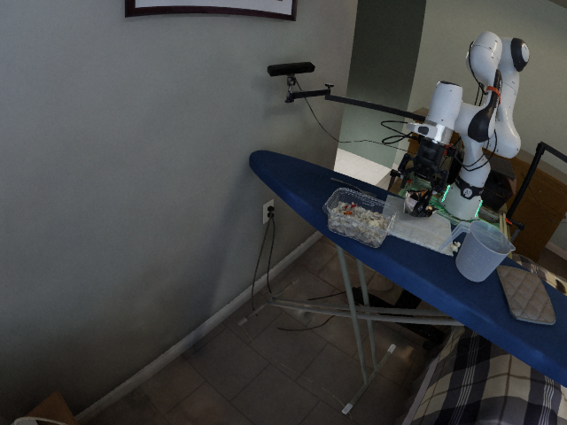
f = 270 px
the beige quilted pot holder near <529, 305> z distance from camera:
48.5 centimeters
depth of the translucent measuring jug near <482, 236>:
60.6 centimeters
farther of point <491, 120> and point <205, 75>:
point <205, 75>
which nearer point <275, 282> vs the clear plastic box near <361, 230>:
the clear plastic box near <361, 230>
deeper of point <299, 134> and point <518, 407>:
point <299, 134>
